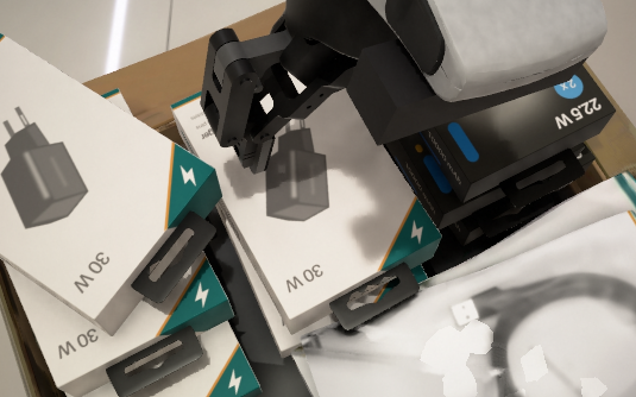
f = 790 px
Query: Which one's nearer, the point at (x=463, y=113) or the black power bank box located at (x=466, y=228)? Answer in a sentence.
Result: Depth-wise, of the point at (x=463, y=113) and the black power bank box located at (x=466, y=228), the nearer is the point at (x=463, y=113).
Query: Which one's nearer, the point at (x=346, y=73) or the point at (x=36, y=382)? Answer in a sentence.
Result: Depth-wise, of the point at (x=346, y=73) and the point at (x=36, y=382), the nearer is the point at (x=346, y=73).
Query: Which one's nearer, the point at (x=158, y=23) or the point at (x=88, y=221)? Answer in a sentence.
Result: Depth-wise, of the point at (x=158, y=23) and the point at (x=88, y=221), the nearer is the point at (x=88, y=221).
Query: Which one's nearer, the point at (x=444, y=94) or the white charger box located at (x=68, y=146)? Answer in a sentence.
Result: Depth-wise, of the point at (x=444, y=94) and the white charger box located at (x=68, y=146), the nearer is the point at (x=444, y=94).
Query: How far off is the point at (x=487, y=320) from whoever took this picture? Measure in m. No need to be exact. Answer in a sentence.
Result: In this image, the depth of the point at (x=487, y=320) is roughly 0.44 m.
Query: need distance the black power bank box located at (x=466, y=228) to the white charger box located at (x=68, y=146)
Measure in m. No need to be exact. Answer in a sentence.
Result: The black power bank box located at (x=466, y=228) and the white charger box located at (x=68, y=146) sit about 0.23 m from each other.
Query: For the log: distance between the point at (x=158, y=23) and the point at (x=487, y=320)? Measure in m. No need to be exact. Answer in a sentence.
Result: The distance from the point at (x=158, y=23) to the point at (x=487, y=320) is 0.47 m.
